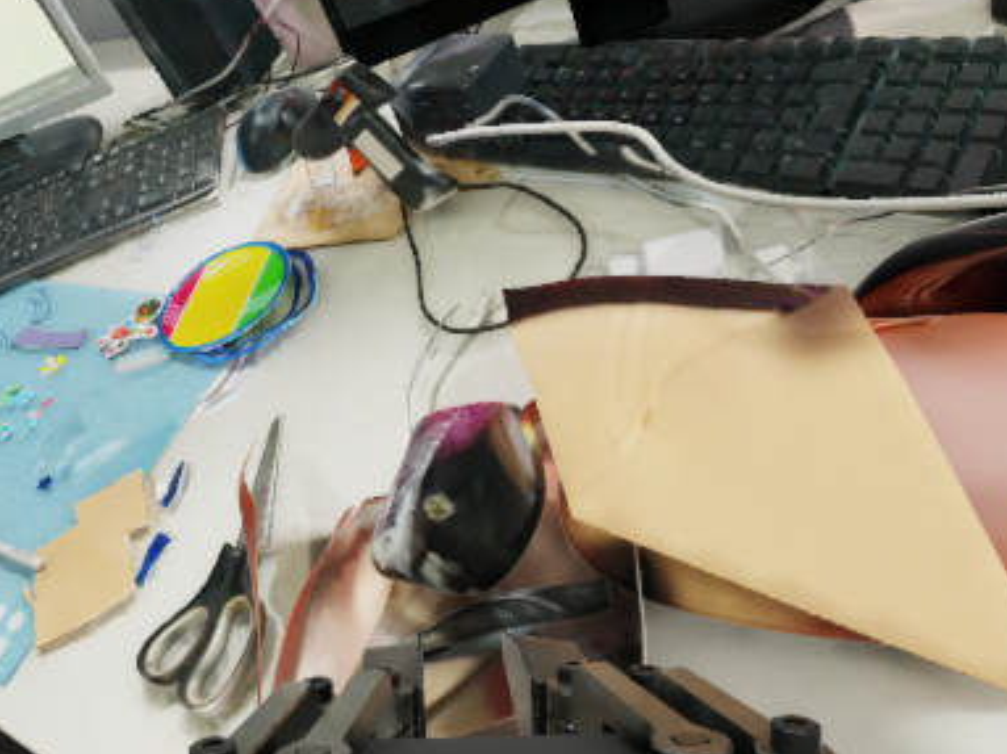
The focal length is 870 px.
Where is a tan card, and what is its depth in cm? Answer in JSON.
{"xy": [695, 382], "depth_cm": 33.5}
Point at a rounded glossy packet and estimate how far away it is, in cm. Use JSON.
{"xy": [432, 524], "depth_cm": 38.1}
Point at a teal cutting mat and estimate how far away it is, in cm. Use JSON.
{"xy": [88, 437], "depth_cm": 61.6}
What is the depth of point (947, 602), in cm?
27.2
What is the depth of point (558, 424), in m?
0.37
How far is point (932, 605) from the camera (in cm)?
27.4
